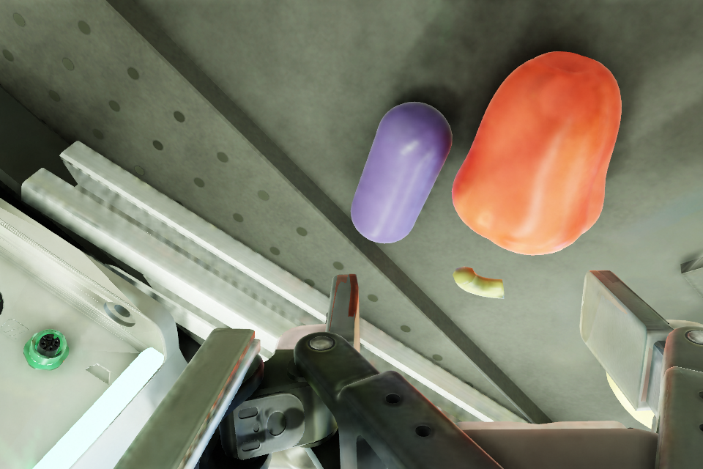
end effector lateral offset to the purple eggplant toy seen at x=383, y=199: 2 centimeters left.
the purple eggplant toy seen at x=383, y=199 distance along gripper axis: 5 centimeters.
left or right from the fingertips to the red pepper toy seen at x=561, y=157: Right.
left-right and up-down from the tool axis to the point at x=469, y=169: 1 centimeter right, then 3 centimeters up.
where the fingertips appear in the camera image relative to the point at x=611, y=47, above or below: Below.
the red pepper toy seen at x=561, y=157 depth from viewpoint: 17 centimeters.
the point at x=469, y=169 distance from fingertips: 5 centimeters.
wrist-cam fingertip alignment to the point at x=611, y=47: 5 centimeters right, then 7 centimeters up.
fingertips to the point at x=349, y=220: 11 centimeters.
